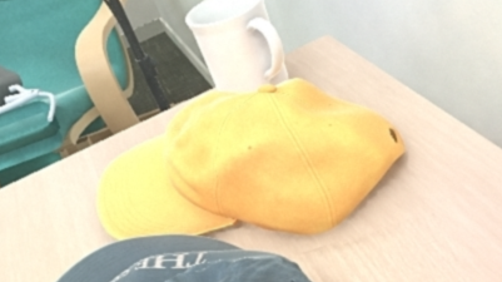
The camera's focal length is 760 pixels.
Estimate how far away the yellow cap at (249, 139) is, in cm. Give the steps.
Actual size ~ 9.9 cm
Endpoints: (248, 93), (252, 224)
Size in pixels = sqrt((252 - 248)**2 + (224 - 93)**2) = 131 px
Distance = focal length * actual size / size in pixels = 760 * 9.9 / 131 = 57.4 cm
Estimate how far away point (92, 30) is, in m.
1.593
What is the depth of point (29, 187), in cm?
75.9
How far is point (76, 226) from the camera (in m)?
0.670
